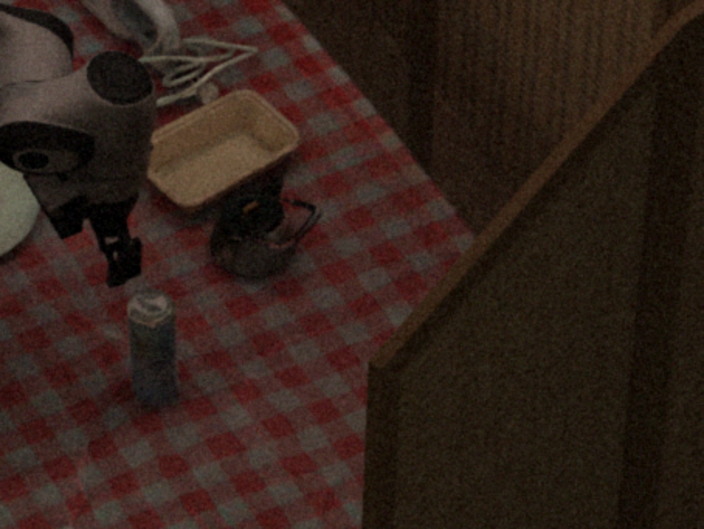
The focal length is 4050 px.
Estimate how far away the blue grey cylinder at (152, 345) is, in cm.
465.3
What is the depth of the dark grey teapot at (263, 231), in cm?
472.5
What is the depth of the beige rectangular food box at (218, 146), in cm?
509.7
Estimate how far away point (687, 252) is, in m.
3.952
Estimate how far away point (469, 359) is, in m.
3.585
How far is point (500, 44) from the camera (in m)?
5.195
